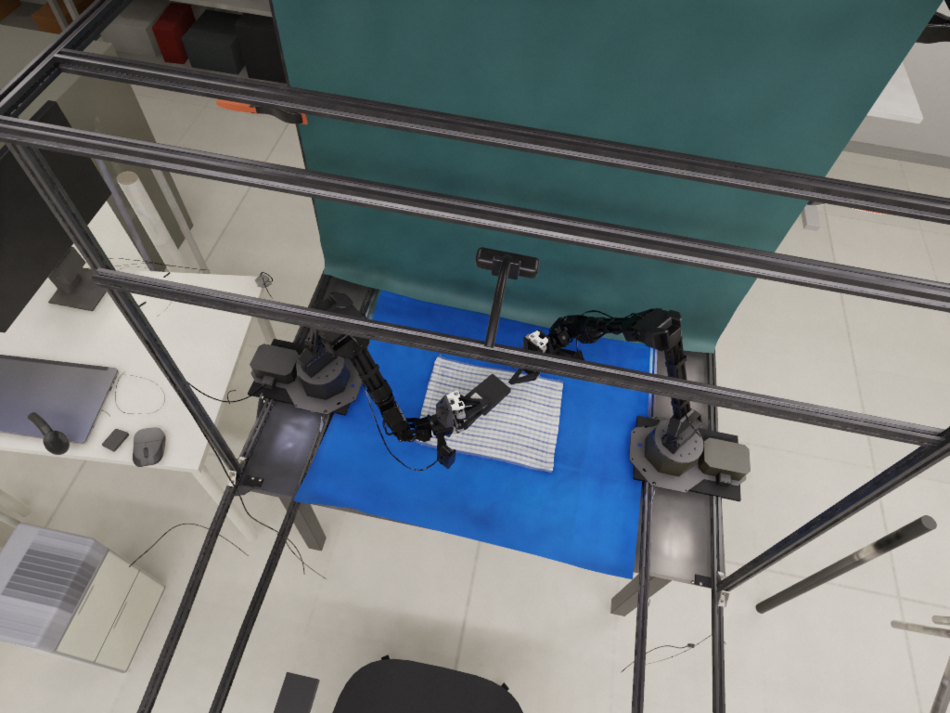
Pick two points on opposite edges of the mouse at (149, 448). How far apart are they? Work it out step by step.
Physical size ≈ 9.7 cm
Edges: (149, 428), (149, 465)
Size in pixels = 465 - 428 = 37 px
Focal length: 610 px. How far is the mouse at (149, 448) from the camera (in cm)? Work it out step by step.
Distance from the camera = focal length · physical size / size in pixels = 610 · 9.7 / 37 = 159.9 cm
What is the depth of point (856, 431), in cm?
79.0
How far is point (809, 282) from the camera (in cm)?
59.9
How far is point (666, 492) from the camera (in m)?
1.544
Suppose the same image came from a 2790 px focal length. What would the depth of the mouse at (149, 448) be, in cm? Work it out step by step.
Distance from the camera = focal length · physical size / size in pixels = 2790 · 9.7 / 37 = 731.4 cm
